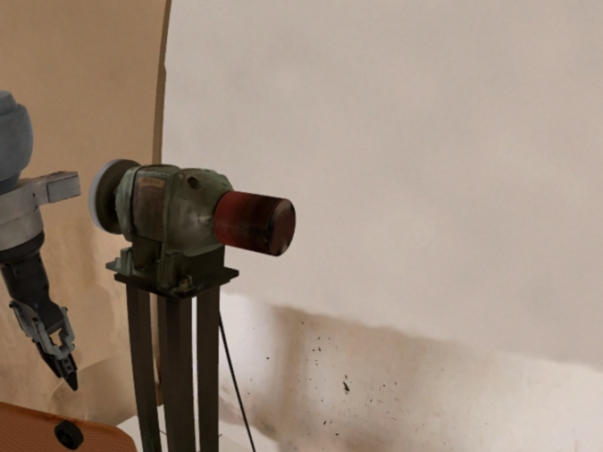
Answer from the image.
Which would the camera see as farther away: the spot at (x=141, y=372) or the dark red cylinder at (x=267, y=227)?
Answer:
The spot at (x=141, y=372).
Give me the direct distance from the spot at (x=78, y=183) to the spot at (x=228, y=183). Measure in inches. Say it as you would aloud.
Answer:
Ten inches.
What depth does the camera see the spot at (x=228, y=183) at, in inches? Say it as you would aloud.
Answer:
Twenty-three inches.
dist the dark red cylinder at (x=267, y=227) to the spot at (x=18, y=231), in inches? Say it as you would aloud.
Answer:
Twelve inches.
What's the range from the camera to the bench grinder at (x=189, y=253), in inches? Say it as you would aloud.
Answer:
Twenty-two inches.
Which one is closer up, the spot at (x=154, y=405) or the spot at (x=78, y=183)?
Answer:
The spot at (x=78, y=183).
